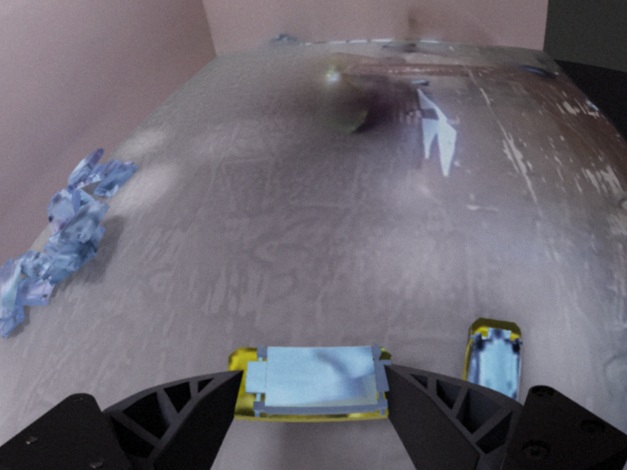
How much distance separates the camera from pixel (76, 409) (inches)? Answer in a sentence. It's roughly 2.1 inches from the lens.
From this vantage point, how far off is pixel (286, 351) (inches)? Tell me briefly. 4.7 inches or so.
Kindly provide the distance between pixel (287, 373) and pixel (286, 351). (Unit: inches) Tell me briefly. 0.4 inches
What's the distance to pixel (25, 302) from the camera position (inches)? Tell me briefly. Close to 7.9 inches.
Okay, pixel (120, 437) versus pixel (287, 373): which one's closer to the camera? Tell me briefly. Pixel (120, 437), I think.
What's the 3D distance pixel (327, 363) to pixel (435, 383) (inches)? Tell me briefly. About 1.5 inches apart.
